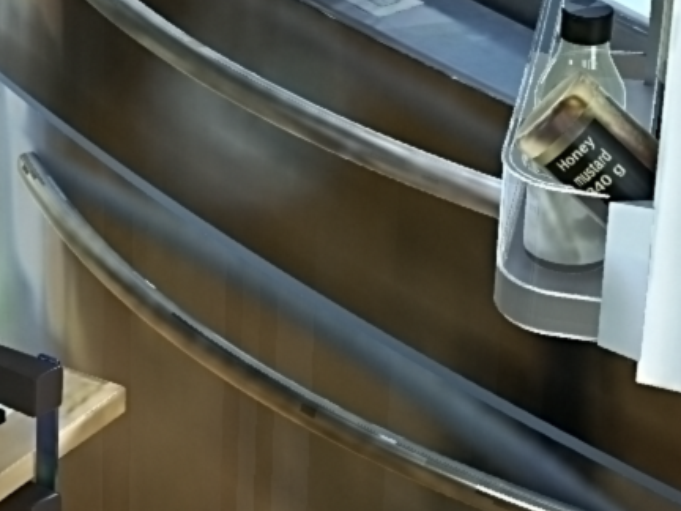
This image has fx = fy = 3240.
the surface at column 421, row 21 depth estimate ... 2.40m
point-to-point distance the jar at column 582, row 160–the surface at column 271, row 298 ... 0.82m
the jar at column 582, row 160 depth from viewpoint ... 1.77m
distance camera to the surface at column 368, row 421 ... 2.45m
depth of the surface at column 49, row 213 ... 2.75m
the surface at column 659, row 369 z distance from camera ... 1.81m
camera proximity the surface at column 62, row 439 vs the surface at column 271, row 298 ... the surface at column 62, row 439
